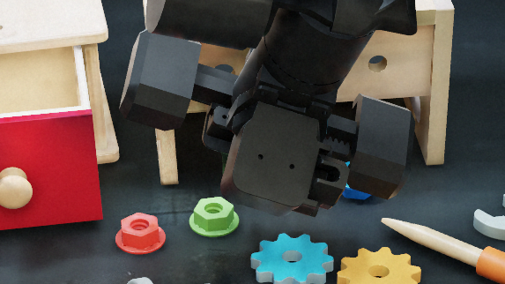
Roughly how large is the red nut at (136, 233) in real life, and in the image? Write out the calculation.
Physical size ≈ 3.3 cm
Endpoints: (117, 233), (164, 233)
Size in pixels = 164 − 117 = 47 px
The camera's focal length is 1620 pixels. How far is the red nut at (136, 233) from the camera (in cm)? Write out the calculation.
Distance = focal length × physical size / size in pixels = 1620 × 3.3 / 47 = 113.7 cm
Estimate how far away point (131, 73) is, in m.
1.00
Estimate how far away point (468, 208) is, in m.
1.12
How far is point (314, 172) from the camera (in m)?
0.99
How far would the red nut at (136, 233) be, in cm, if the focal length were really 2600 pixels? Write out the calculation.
Distance = focal length × physical size / size in pixels = 2600 × 3.3 / 47 = 182.6 cm
